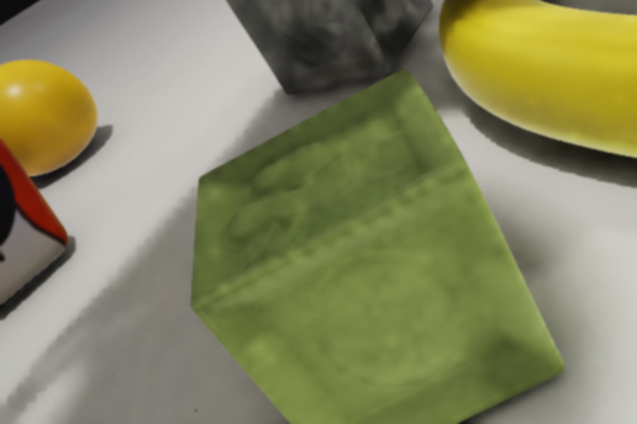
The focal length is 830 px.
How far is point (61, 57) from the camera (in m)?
0.633
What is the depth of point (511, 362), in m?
0.166
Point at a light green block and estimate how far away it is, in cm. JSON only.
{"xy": [358, 244], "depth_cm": 14.7}
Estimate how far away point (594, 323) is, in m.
0.175
